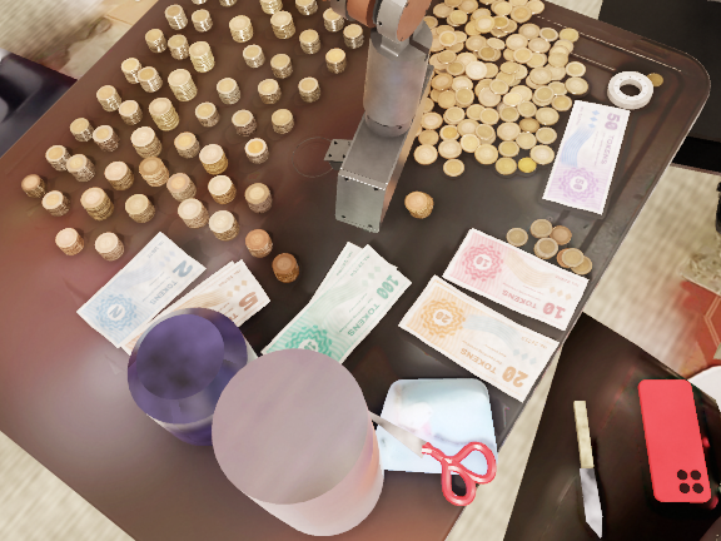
### what is distance of the green note at <333, 312> to the camera
[centimetres]
77.8cm

### Estimate the camera's range to point <434, 124>. [centimetres]
87.7cm

### What's the spatial distance between the red note at <501, 269> and the orange note at <437, 319> in centimetres?
8.9cm

### please estimate depth for the red phone at <691, 480>
[centimetres]
97.6cm

### Report the depth value at the red note at <501, 269>. [centimetres]
78.0cm

### The tall glossy cylinder at <311, 463> — depth in centimetres?
52.1cm

### How far does the pale blue container at <406, 432> lie from the point of view of this shot in centimetres?
68.8cm

### Depth reading at the purple banknote at <578, 169> in centimetres?
83.0cm

